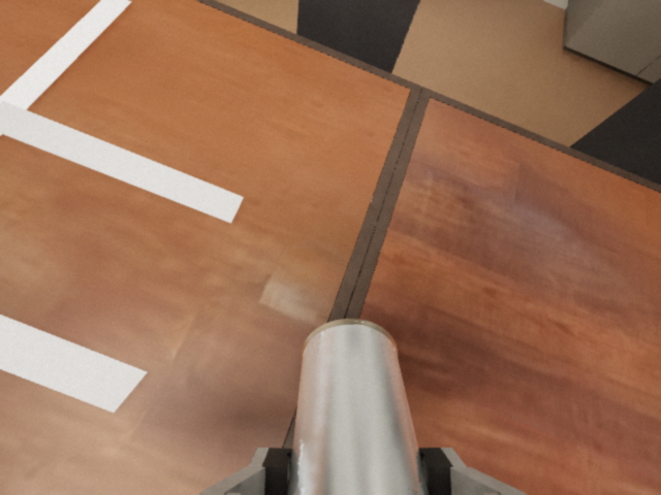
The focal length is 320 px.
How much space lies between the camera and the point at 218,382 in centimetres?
21.1

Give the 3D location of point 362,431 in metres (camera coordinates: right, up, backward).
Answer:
(0.011, -0.066, -0.113)

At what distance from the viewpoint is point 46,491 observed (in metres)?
0.178

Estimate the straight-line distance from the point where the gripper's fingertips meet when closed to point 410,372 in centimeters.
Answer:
11.1

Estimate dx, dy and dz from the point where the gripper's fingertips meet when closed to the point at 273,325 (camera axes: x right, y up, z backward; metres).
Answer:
(-0.052, 0.035, -0.096)

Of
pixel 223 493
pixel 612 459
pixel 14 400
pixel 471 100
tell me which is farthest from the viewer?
pixel 471 100

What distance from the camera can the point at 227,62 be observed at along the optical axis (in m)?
0.313

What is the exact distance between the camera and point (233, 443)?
20.0cm

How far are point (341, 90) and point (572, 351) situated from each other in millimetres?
318

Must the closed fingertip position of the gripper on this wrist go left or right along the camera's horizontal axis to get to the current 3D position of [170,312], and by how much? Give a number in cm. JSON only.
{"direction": "left", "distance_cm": 12.2}

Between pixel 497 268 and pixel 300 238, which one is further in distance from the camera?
pixel 497 268

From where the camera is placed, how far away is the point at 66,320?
210mm

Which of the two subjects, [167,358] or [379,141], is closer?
[167,358]

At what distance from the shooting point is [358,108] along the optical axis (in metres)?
0.319

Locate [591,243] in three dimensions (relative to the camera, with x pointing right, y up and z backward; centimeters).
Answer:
(25.2, 0.3, -30.5)

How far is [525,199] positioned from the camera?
312 millimetres

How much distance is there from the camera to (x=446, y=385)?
9.25 inches

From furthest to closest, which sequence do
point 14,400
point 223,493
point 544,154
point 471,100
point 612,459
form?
1. point 471,100
2. point 544,154
3. point 612,459
4. point 14,400
5. point 223,493

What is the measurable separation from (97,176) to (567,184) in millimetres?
437

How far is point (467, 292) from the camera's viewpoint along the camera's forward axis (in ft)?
0.870

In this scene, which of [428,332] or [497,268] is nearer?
[428,332]

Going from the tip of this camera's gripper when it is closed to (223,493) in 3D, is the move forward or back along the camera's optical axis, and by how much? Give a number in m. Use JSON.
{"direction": "back", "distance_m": 0.035}

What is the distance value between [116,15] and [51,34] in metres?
0.059

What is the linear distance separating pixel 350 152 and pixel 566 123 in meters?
1.686

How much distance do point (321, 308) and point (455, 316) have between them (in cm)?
11.0

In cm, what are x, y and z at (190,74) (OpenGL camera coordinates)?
(-13.3, 16.4, -30.0)

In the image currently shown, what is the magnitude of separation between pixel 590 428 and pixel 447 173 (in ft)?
0.773
